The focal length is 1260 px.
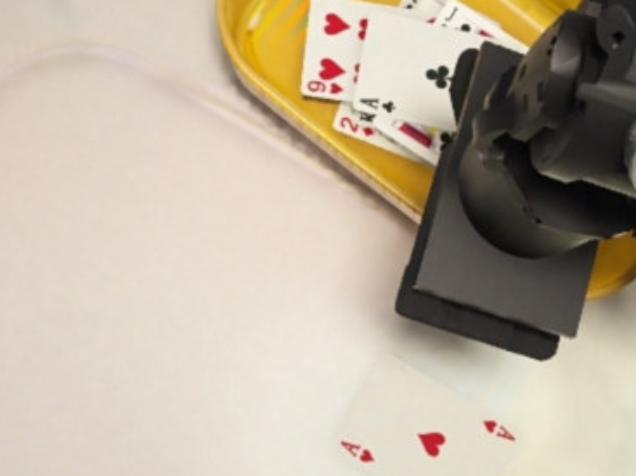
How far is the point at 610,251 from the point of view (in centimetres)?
65.2

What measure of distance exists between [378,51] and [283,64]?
52mm

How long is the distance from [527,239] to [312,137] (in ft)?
0.72

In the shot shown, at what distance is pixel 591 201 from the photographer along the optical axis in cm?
41.4

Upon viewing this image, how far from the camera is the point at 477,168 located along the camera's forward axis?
451 mm

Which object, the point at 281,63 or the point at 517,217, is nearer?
the point at 517,217

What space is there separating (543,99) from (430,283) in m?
0.13

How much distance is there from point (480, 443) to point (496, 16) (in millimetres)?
234

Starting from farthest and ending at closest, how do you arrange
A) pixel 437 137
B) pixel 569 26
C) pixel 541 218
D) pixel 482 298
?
pixel 437 137
pixel 482 298
pixel 541 218
pixel 569 26

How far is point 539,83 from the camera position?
35.4 cm

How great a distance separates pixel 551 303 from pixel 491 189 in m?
0.06

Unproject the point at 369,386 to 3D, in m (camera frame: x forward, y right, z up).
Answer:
(0.651, 0.027, -0.076)

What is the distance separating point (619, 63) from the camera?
33.0 centimetres

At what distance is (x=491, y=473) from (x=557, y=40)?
14.02 inches

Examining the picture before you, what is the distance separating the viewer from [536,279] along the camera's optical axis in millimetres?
475

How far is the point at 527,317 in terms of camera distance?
1.550 ft

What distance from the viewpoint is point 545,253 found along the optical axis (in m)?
0.46

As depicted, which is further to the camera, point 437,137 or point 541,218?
point 437,137

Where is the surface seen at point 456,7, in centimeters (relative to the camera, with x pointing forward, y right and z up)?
(67.5, 7.5, 12.5)

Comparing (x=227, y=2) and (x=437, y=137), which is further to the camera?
(x=437, y=137)

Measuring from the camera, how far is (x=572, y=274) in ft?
1.57

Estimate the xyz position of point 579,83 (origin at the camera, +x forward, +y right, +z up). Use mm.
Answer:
(334, 71, 41)

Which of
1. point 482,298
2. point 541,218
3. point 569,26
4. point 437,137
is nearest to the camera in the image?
point 569,26
